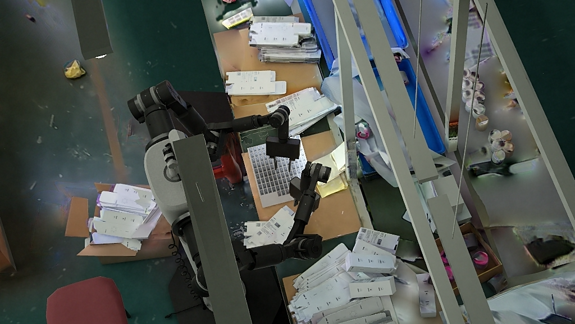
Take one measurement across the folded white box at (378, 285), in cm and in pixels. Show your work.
Actual span ≈ 18.3 cm
Edges: (349, 289), (395, 284)
Span in pixels = √((395 − 349)² + (289 − 284)²) = 46 px
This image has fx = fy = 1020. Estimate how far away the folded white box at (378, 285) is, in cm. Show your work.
Depth = focal length × actual span ÷ span in pixels = 1020 × 18.3 ÷ 46 = 405.8 cm
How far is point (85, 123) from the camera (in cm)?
556.0
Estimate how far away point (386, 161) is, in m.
4.362
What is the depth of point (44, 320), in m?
5.052
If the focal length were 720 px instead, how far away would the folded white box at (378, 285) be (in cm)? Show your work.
Depth = focal length × actual span ÷ span in pixels = 720 × 18.3 ÷ 46 = 286.4 cm
